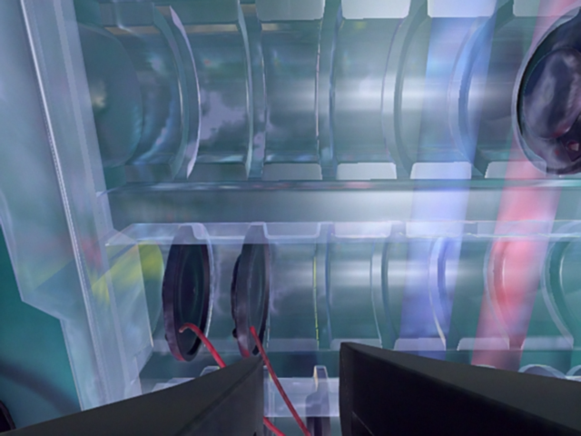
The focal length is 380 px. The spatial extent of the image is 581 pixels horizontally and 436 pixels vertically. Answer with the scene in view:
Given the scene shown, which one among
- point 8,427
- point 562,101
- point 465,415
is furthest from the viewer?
point 8,427

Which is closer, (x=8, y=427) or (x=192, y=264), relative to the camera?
(x=192, y=264)

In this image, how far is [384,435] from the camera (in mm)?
42

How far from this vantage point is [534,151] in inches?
4.20

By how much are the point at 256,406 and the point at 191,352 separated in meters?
0.059

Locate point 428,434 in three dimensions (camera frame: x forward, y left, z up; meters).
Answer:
(0.031, -0.011, -0.017)

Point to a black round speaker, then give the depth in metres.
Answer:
(185,304), 0.108 metres

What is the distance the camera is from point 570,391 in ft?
0.082

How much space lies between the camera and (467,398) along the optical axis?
0.025m

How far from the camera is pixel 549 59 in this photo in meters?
0.095

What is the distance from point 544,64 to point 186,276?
0.362ft

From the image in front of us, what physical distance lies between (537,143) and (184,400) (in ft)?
0.358

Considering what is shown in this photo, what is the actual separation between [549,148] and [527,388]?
3.69 inches

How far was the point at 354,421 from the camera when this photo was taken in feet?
0.199

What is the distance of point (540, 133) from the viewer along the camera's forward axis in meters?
0.099

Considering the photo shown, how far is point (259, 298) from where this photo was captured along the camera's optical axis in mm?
114

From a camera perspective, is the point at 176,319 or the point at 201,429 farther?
the point at 176,319

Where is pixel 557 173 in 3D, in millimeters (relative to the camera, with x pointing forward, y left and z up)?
(98, -69, 11)
